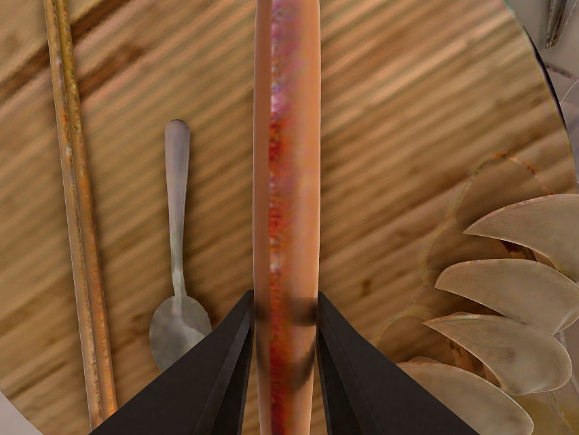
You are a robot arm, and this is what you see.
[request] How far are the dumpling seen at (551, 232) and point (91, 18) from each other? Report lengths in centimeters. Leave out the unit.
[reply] 22.5
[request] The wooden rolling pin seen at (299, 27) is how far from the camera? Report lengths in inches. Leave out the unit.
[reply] 2.9
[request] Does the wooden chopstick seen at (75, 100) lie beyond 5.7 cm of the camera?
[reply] Yes
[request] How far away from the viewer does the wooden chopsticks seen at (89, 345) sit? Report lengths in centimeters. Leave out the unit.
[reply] 11.8
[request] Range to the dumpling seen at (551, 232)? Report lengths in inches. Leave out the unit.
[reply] 3.9
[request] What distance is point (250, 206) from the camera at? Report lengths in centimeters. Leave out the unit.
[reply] 11.7
